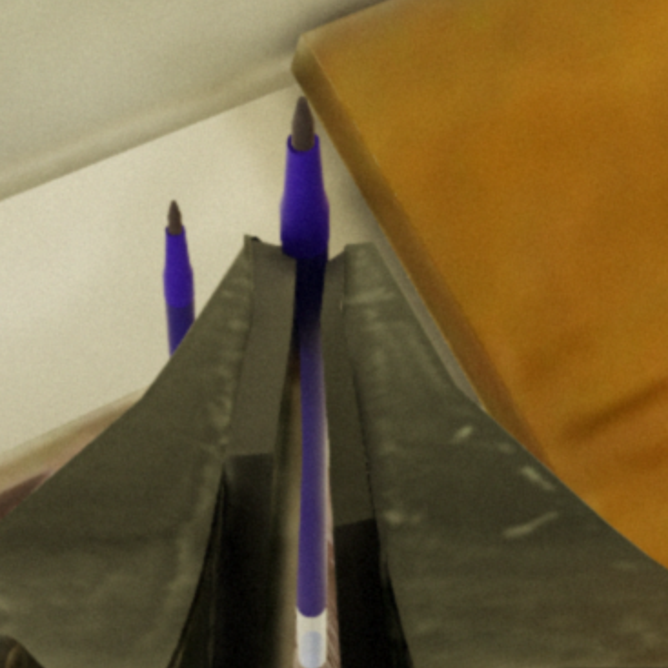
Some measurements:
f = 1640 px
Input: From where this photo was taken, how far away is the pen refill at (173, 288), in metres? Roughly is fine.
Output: 0.22
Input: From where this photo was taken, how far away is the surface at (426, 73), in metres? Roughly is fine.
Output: 0.35
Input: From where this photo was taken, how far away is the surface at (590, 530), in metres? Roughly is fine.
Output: 0.09
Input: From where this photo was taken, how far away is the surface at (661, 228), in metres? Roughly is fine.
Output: 0.35
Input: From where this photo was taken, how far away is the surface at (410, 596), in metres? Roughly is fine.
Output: 0.08
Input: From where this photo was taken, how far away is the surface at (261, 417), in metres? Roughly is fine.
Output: 0.10
